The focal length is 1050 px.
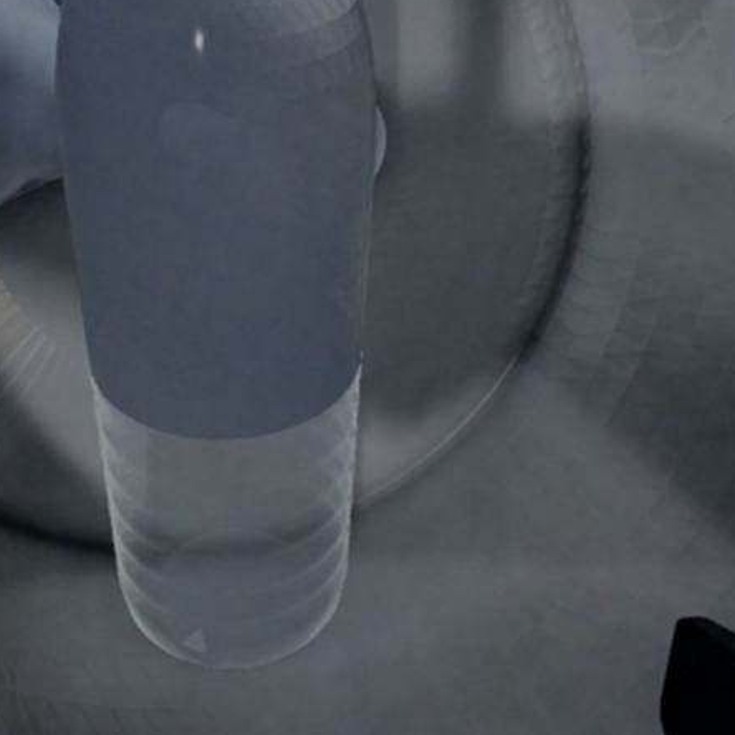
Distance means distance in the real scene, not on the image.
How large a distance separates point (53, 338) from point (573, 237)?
0.148m

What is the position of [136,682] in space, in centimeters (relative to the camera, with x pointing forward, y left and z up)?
(25.9, 5.7, -7.8)

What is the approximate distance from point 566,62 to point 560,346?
0.078 metres

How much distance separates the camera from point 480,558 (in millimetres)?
276

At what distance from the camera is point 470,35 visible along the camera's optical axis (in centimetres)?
27.4

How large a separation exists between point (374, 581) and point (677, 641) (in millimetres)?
179

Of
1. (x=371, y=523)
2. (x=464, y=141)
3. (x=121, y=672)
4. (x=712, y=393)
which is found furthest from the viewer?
(x=371, y=523)

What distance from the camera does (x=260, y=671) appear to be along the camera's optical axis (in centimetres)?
26.7

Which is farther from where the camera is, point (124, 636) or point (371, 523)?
point (371, 523)

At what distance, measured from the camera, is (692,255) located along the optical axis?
24.8cm

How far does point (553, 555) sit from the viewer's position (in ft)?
0.851

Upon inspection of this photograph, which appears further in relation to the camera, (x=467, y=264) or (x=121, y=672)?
(x=467, y=264)

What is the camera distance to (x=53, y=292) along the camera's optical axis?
0.274 m

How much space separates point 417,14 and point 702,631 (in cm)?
19.9

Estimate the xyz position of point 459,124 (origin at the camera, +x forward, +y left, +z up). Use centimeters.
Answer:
(28.2, -2.5, 6.5)

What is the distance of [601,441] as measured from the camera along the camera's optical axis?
0.267m

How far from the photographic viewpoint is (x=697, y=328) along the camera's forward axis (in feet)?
0.805
